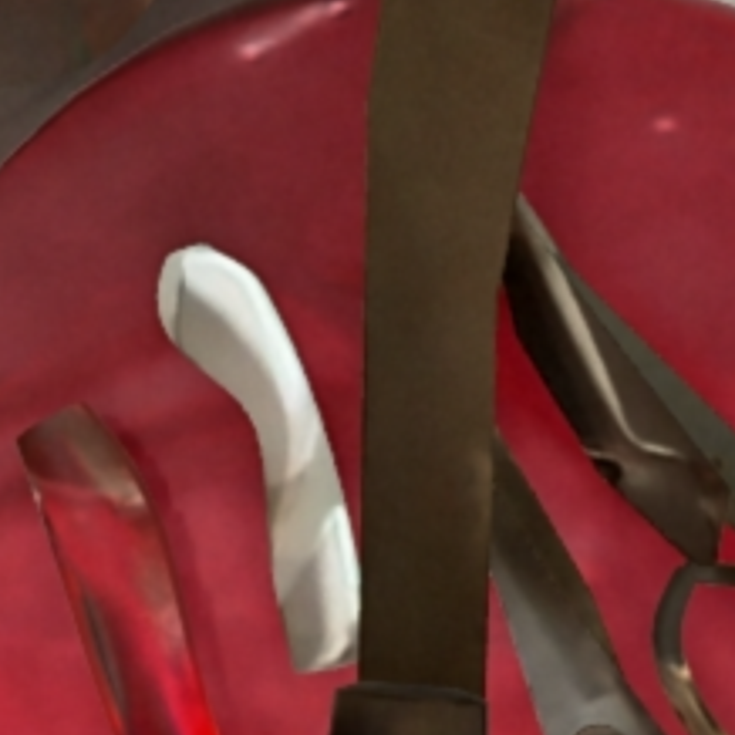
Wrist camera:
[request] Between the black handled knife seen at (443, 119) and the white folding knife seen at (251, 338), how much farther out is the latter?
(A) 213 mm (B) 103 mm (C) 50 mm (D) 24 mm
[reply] (C)
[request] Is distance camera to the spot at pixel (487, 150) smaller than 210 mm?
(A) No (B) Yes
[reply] (B)
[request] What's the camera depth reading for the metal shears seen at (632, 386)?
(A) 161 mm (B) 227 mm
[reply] (A)
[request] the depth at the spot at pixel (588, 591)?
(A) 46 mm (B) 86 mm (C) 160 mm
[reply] (C)
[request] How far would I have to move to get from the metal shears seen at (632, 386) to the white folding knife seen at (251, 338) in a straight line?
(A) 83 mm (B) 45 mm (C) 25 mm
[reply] (A)
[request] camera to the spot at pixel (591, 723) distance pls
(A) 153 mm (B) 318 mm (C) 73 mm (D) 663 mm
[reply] (A)
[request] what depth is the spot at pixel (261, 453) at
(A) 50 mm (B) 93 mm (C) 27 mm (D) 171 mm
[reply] (D)
